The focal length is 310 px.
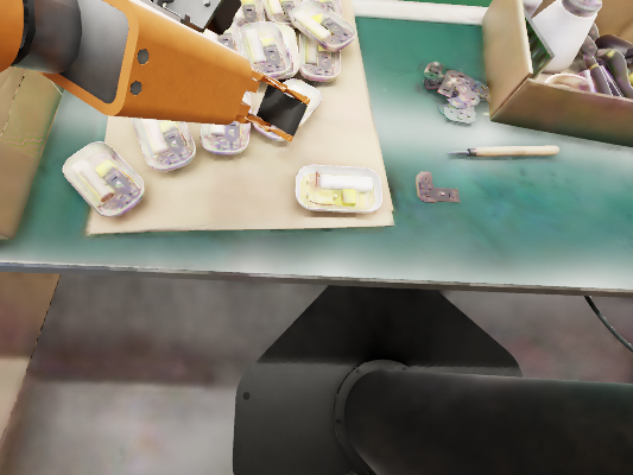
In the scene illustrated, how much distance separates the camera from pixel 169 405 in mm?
865

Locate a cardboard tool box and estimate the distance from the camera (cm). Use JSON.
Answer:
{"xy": [590, 114], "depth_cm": 36.5}

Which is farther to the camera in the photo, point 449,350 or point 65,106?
point 449,350

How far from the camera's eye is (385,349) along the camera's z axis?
615 millimetres

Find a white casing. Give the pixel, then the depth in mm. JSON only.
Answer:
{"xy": [340, 181], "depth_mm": 320}

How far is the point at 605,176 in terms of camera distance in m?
0.384

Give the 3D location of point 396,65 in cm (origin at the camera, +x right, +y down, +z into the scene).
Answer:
(10.2, -22.4, 41.6)

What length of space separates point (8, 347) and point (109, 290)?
391 mm

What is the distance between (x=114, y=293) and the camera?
3.139 ft

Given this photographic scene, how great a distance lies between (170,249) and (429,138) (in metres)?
0.312

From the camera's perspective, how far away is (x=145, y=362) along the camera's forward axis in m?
0.897

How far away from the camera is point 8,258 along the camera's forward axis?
0.267m

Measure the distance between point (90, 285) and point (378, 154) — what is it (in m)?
1.030

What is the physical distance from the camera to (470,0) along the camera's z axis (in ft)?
1.621

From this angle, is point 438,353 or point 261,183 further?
point 438,353

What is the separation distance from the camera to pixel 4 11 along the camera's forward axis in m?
0.083

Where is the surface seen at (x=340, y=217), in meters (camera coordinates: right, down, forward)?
(0.023, -0.020, 0.318)

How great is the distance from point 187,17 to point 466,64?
0.402 meters
